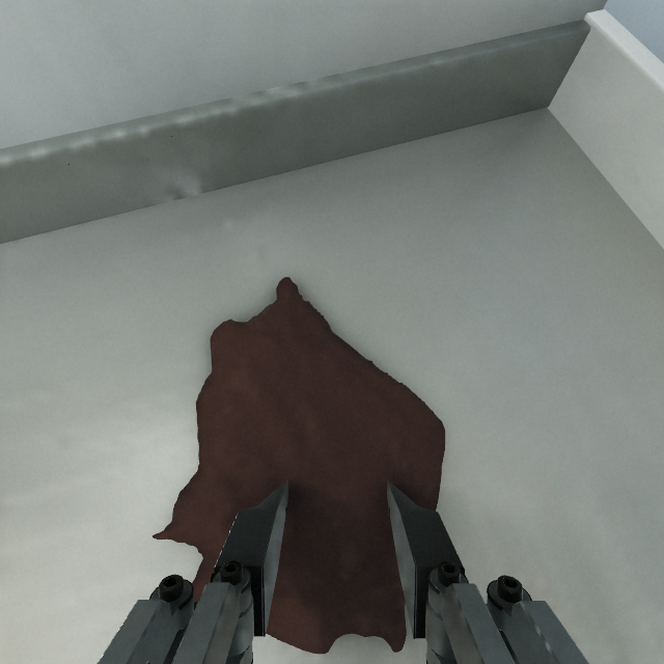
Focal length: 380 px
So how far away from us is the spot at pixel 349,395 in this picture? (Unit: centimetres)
It's roughly 17.2 centimetres from the lens.
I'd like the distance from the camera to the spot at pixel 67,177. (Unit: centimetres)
Somewhere near 19.5 centimetres.
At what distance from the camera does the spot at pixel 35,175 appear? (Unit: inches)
The spot at pixel 35,175 sits about 7.4 inches away.
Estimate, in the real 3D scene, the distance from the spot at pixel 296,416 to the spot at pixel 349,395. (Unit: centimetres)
They're about 2.6 centimetres apart.
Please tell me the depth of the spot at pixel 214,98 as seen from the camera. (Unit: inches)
Roughly 7.6 inches from the viewpoint.
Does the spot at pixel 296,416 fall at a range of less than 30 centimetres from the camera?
Yes.
